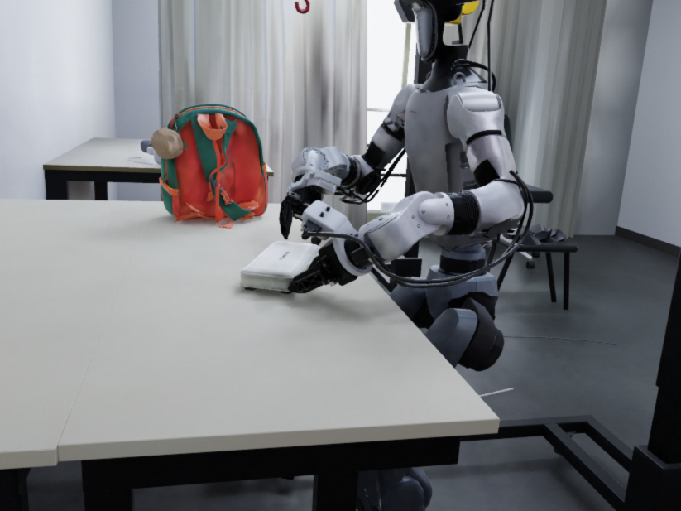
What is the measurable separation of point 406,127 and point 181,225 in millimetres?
529

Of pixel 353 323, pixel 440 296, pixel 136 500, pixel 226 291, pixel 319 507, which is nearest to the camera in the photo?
pixel 319 507

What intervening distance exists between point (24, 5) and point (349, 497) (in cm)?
199.4

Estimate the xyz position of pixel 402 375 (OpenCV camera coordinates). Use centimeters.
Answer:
(6.8, 13.1, 71.1)

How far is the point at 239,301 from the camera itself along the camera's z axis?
0.930 m

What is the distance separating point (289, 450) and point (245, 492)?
122.4 centimetres

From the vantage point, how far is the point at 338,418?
0.609m

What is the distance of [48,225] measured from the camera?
1.334 metres

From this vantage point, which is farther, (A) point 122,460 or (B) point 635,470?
(B) point 635,470

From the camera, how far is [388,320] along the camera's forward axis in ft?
2.900

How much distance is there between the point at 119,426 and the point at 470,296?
779 mm

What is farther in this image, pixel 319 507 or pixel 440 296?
pixel 440 296

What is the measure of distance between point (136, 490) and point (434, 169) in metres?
1.181

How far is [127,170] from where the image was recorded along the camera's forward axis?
91.97 inches

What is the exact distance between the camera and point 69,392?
0.634m

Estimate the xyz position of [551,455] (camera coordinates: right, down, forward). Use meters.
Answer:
(0.644, 0.609, 1.984)

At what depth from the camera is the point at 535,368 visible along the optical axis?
8.635 ft

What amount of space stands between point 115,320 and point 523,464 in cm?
147.4

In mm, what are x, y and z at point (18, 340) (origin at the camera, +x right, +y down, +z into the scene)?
(-368, 97, 750)

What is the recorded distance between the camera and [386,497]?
45.77 inches

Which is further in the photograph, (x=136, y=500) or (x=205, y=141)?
(x=136, y=500)

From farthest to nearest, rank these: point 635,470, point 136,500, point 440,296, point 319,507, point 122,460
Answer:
point 136,500, point 635,470, point 440,296, point 319,507, point 122,460

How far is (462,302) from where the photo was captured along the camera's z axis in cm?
121.4
